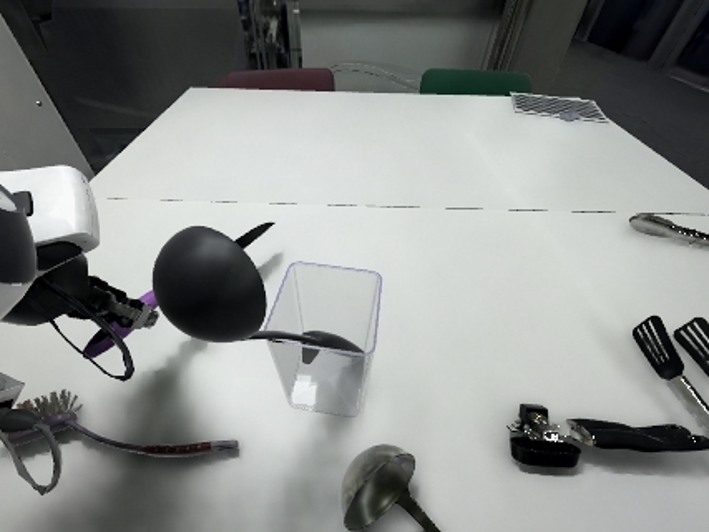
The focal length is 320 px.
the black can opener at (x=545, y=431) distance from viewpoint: 365 mm
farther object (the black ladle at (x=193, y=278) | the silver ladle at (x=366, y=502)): the silver ladle
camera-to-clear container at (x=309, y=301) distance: 404 mm
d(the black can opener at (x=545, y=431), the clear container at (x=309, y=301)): 303 mm
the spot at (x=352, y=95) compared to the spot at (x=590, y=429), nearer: the spot at (x=590, y=429)
